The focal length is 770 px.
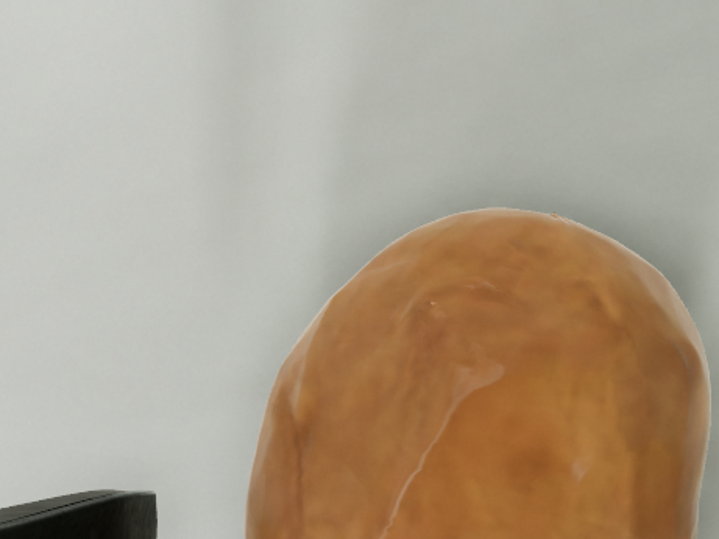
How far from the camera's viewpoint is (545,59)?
0.421ft

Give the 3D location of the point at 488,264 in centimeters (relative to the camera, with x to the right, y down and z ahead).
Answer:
(1.6, -0.1, 9.2)

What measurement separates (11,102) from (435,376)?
96 mm

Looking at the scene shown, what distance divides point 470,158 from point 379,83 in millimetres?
20

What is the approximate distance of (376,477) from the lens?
8.8 centimetres

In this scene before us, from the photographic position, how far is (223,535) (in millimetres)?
149

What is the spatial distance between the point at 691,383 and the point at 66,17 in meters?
0.116

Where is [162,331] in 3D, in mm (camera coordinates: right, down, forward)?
(-34, 11, 145)

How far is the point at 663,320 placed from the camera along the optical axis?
0.286 feet

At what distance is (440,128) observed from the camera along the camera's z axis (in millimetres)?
132

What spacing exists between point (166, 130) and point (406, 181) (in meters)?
0.042

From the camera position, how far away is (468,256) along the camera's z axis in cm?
9.4

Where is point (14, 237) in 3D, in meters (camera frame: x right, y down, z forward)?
(-0.059, -0.005, 0.146)

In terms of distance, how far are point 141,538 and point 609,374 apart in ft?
0.236

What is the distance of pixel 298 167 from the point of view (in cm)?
13.7

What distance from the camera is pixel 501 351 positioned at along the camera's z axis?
8.5cm

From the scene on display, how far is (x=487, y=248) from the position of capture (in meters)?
0.093
